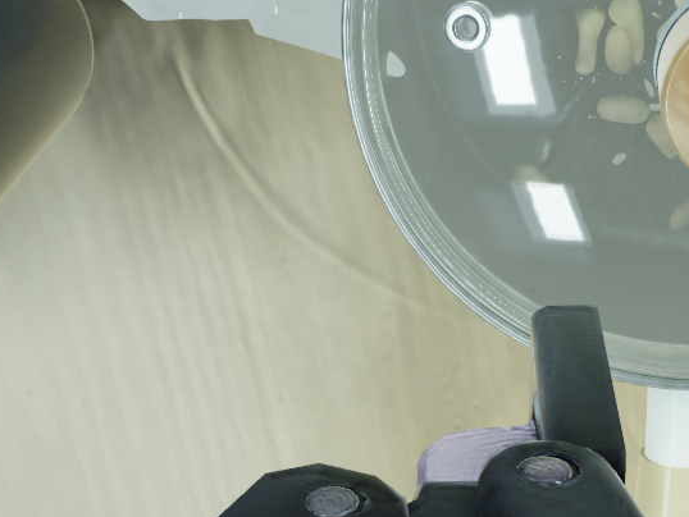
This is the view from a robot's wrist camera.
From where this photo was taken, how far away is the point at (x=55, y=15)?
37.6 cm.
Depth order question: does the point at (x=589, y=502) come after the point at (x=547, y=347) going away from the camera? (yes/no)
No.
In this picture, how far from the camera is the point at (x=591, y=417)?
13.6 cm.
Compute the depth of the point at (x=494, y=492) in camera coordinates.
12.0 cm.
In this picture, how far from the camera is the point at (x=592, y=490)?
11.9 cm.
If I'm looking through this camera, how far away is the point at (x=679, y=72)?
27.6 cm.
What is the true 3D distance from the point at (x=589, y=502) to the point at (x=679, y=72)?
17.3 cm.
